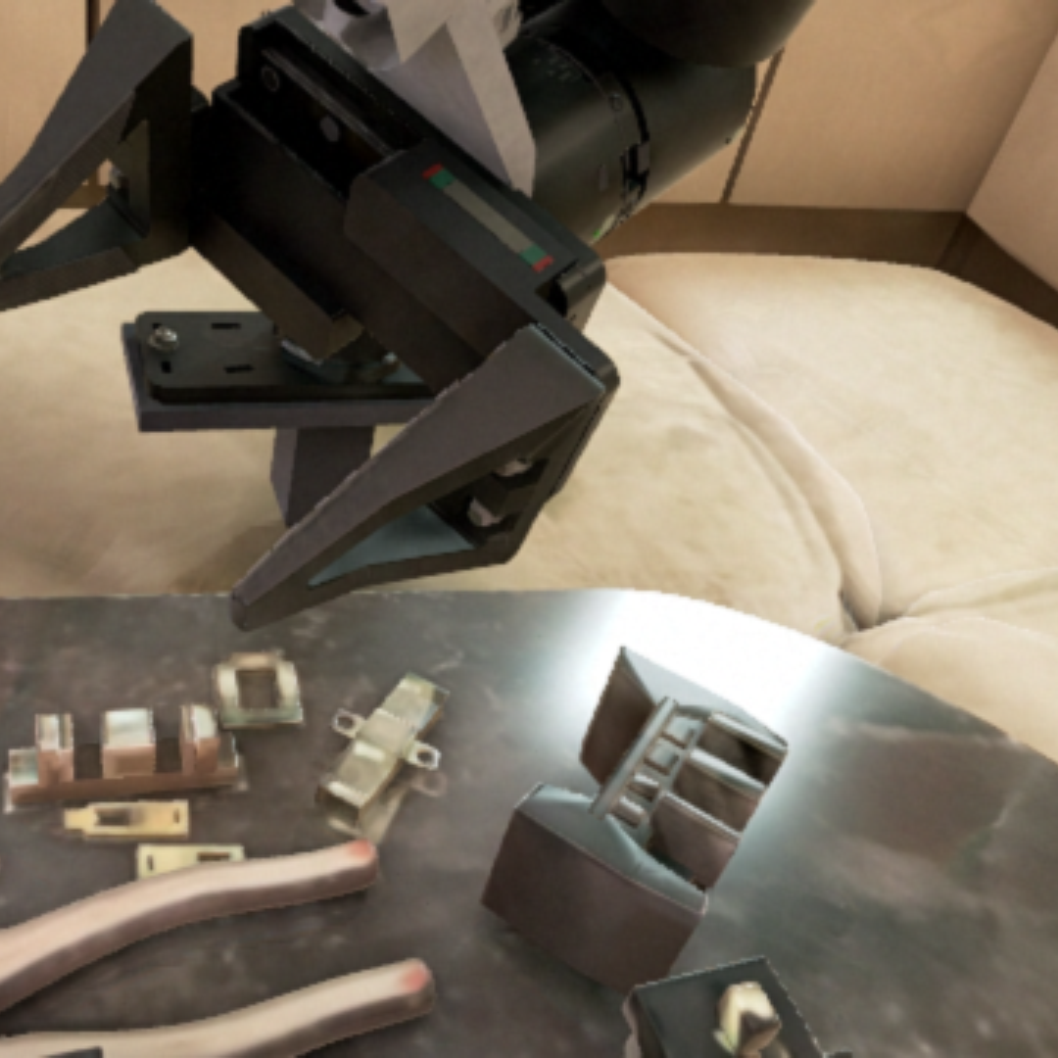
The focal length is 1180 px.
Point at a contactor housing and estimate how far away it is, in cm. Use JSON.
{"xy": [627, 883], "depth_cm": 32.4}
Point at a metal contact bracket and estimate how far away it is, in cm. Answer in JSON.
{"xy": [389, 739], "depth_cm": 40.9}
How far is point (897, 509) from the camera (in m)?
0.817
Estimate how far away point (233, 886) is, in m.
0.357
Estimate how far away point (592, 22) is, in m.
0.289
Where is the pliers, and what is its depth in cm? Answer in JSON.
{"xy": [157, 903], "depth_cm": 34.9}
